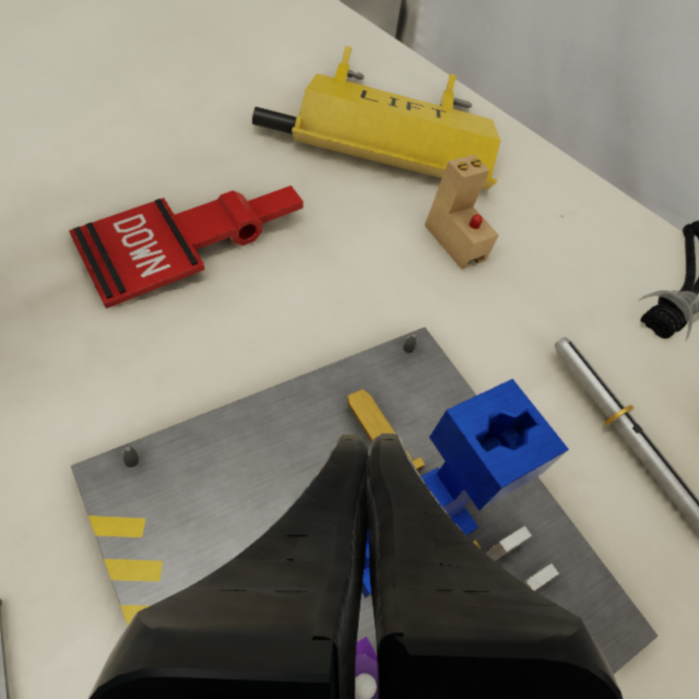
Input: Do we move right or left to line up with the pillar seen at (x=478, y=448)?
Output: Right
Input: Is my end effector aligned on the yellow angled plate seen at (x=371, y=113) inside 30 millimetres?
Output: No
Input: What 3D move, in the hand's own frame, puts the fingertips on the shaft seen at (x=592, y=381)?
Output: 13.9 centimetres to the right, 8.5 centimetres down, 23.2 centimetres forward
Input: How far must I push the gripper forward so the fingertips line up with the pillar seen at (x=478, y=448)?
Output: 8.7 centimetres
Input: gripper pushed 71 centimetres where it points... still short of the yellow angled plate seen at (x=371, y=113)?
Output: No
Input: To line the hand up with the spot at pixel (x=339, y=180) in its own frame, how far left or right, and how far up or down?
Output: 2.7 centimetres to the left, 2.2 centimetres up
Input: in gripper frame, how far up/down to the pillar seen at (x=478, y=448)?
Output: 4.6 centimetres down
